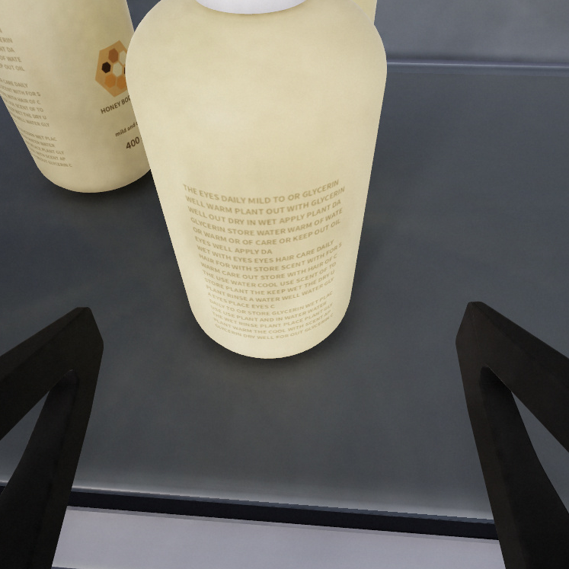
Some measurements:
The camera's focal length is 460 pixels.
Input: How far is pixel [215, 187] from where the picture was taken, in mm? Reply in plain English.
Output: Pixel [215, 187] lies at roughly 118 millimeters from the camera.
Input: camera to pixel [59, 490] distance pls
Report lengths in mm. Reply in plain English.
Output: Pixel [59, 490] lies at roughly 96 millimeters from the camera.
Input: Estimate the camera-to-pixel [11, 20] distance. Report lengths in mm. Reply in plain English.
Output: Seen from the camera, pixel [11, 20] lies at a depth of 184 millimeters.
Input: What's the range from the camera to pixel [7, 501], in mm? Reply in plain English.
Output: Pixel [7, 501] lies at roughly 92 millimeters from the camera.
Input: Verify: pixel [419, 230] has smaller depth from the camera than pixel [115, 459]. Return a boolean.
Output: False
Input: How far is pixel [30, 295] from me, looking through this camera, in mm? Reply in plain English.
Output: In camera coordinates, pixel [30, 295] has a depth of 217 millimeters.
